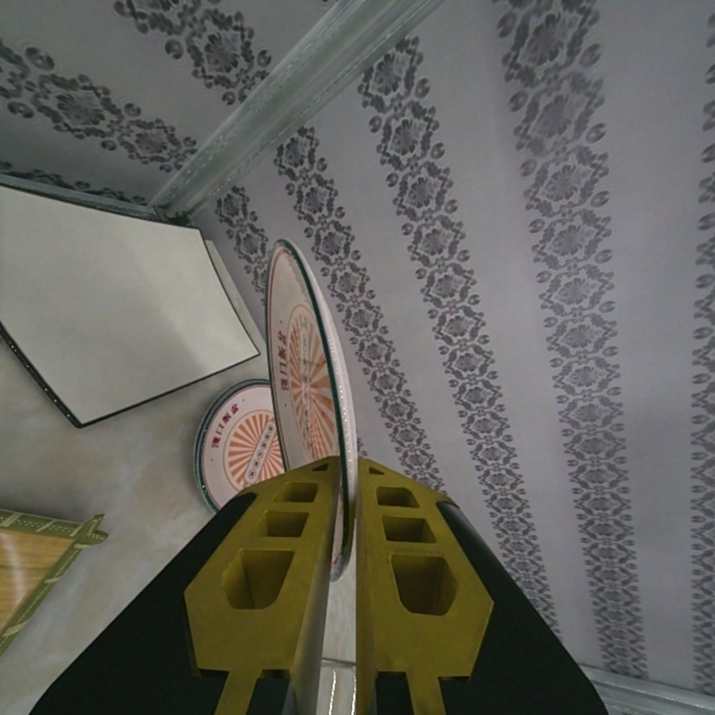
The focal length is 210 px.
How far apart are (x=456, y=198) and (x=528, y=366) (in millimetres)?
245

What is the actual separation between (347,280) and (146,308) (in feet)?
0.847

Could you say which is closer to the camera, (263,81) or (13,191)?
(13,191)

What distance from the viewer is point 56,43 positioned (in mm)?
163

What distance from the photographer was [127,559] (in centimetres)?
20.0

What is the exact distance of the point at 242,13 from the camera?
186 mm

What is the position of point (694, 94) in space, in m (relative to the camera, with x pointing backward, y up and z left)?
(-0.188, 0.230, -0.295)

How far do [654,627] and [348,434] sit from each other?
0.825 meters

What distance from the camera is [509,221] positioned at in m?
0.255

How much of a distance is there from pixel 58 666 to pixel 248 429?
21.4 cm

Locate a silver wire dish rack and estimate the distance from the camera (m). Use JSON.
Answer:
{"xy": [343, 665], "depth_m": 0.285}

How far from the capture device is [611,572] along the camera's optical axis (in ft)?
1.285

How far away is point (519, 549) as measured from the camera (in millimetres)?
435

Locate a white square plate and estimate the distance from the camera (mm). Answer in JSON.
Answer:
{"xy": [118, 330], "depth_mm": 231}

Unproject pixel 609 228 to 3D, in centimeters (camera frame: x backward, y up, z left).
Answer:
(-23.4, 14.1, -27.4)

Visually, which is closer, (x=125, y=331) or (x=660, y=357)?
(x=125, y=331)

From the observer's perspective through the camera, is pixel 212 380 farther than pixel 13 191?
Yes

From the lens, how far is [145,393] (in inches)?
9.02

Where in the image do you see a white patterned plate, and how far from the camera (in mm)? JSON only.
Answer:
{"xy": [195, 456], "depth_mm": 248}

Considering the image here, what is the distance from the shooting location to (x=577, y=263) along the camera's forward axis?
0.827ft
